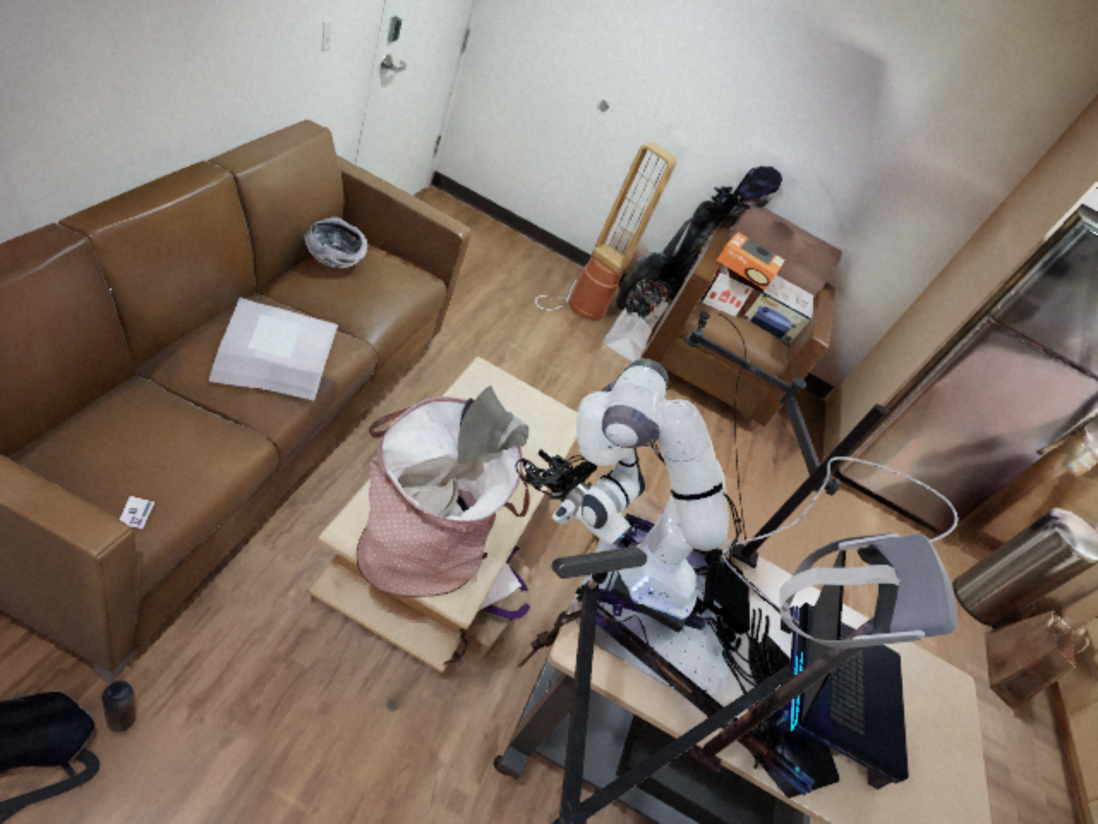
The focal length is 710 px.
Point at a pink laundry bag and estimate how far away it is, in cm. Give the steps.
Location: (412, 569)
Edge pixels: (436, 595), (456, 398)
Span in the image = sqrt((456 - 436)**2 + (595 - 398)**2) = 198 px
Actual span ~ 57.5 cm
Distance from the camera = focal length * actual span / span in the image = 710 * 57.5 / 198 = 206.2 cm
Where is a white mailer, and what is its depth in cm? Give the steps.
Location: (282, 366)
Edge pixels: (223, 338), (323, 366)
Span in the image = sqrt((323 - 223)**2 + (366 - 338)**2) = 104 px
Actual span ~ 34.4 cm
Distance from the camera = focal length * actual span / span in the image = 710 * 34.4 / 104 = 234.8 cm
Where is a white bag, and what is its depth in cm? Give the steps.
Location: (630, 304)
Edge pixels: (619, 353), (659, 283)
Span in the image = sqrt((659 - 619)**2 + (353 - 283)**2) = 81 px
Actual span ~ 46.6 cm
Distance from the camera = focal length * actual span / span in the image = 710 * 46.6 / 81 = 408.5 cm
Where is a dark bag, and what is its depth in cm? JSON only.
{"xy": [36, 718], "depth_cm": 179.9}
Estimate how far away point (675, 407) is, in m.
1.484
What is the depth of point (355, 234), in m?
2.864
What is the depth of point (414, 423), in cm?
188.5
